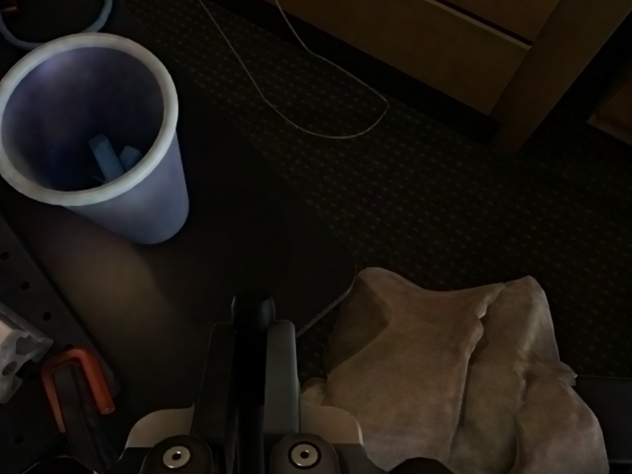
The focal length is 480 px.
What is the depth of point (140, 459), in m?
0.089
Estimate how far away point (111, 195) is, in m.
0.210
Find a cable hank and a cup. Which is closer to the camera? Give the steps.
Cable hank: at (106, 12), depth ≈ 36.1 cm
Cup: at (29, 153), depth ≈ 24.1 cm
Comparison: 24.1 < 36.1
Closer to the camera: cup
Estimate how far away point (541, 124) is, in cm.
110.3
